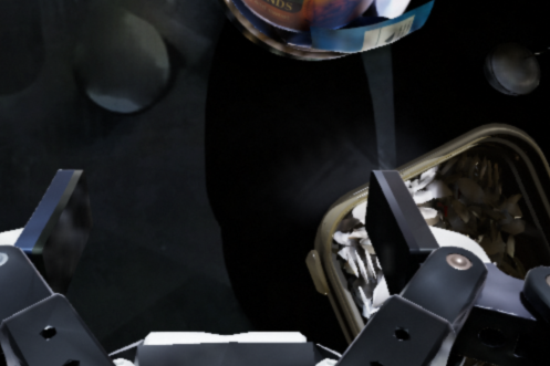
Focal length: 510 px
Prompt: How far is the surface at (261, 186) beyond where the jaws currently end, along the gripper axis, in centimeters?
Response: The fingertips would draw level with the surface at (261, 186) after a forward move of 12.9 centimeters.

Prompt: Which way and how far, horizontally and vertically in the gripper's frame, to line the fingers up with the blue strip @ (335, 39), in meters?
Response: The sideways and vertical offset from the gripper's axis to the blue strip @ (335, 39) is 0.052 meters right and 0.017 meters up.

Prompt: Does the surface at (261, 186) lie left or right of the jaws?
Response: To bring the tool in line with the surface at (261, 186), nudge it right.

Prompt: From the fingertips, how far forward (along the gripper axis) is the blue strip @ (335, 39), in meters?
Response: Moving straight along its axis, the tool tip reaches the level of the blue strip @ (335, 39) after 0.098 meters.

